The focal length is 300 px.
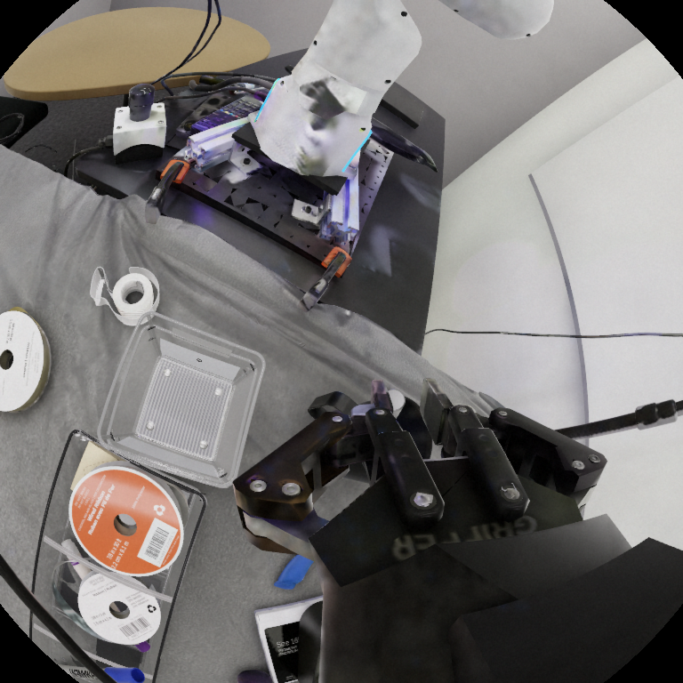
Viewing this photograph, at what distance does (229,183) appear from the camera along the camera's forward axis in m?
0.34

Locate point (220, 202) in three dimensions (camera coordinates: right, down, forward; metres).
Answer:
(-0.153, -0.176, 0.325)

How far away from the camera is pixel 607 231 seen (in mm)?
566

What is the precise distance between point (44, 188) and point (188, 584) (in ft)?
1.67

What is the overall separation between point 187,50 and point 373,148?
59.0 centimetres

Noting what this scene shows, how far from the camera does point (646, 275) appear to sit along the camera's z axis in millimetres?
428

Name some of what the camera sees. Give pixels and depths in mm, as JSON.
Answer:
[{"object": "clear tape", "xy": [130, 285], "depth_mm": 249}, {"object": "empty clear container", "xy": [184, 396], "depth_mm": 238}, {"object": "orange-red ribbon spool", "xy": [155, 526], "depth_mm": 170}]

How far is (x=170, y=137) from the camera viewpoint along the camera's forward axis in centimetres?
32.9

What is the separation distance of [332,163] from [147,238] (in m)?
0.25

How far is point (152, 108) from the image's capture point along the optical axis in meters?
0.26

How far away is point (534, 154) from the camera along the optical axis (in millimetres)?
1008

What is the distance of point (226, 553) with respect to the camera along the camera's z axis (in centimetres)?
22.8

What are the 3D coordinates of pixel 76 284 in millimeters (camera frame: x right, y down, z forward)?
(-287, -62, 226)

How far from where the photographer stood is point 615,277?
1.686 feet

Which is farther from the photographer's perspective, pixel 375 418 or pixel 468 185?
pixel 468 185

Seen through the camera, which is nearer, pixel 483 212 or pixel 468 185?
pixel 483 212

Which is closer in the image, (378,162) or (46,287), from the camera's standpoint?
(46,287)

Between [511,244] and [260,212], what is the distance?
986 millimetres
